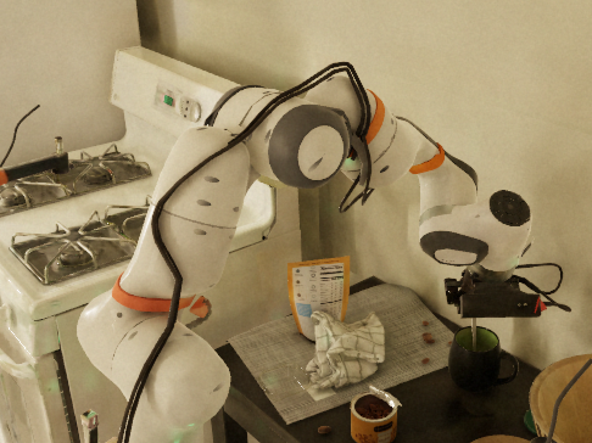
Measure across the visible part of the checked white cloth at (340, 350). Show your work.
Physical size ~ 14.1 cm
Opposite edges: (315, 350), (384, 350)
Size in the image = 384 - 315 = 69 px
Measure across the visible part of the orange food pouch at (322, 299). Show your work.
Physical size ~ 12.4 cm
Opposite edges: (289, 299), (348, 299)
Size in the image = 348 - 289 = 59 px
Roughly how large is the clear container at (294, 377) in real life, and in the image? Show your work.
Physical size ~ 9.2 cm
Opposite edges: (264, 389), (308, 375)
Size in the image = sqrt((308 - 264)**2 + (389 - 375)**2) = 46 px
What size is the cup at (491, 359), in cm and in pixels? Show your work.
Physical size ~ 12.9 cm
Opposite edges: (448, 359), (516, 359)
Size in the image = 516 - 448 = 68 px
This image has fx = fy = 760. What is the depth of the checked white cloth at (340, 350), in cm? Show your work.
Distance = focal length * physical size / size in the image = 760 * 14.1 / 69 = 155.3 cm
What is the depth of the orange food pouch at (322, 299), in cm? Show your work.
Distance = focal length * physical size / size in the image = 760 * 12.4 / 59 = 159.7 cm
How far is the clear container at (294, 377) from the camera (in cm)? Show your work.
Distance = focal length * physical size / size in the image = 760 * 9.2 / 46 = 152.0 cm
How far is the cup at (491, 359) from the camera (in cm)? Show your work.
Distance = focal length * physical size / size in the image = 760 * 12.9 / 68 = 144.2 cm
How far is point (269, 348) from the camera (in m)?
1.630
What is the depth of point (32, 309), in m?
1.470
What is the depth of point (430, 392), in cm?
150.6
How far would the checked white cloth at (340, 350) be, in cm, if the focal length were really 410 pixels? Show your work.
Distance = focal length * physical size / size in the image = 410 * 14.1 / 69 = 83.8 cm
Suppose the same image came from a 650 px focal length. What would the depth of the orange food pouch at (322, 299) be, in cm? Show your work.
Distance = focal length * physical size / size in the image = 650 * 12.4 / 59 = 136.6 cm
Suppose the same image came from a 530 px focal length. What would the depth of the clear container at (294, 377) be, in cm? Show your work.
Distance = focal length * physical size / size in the image = 530 * 9.2 / 46 = 106.0 cm
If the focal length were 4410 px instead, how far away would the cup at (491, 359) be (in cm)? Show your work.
Distance = focal length * physical size / size in the image = 4410 * 12.9 / 68 = 836.6 cm
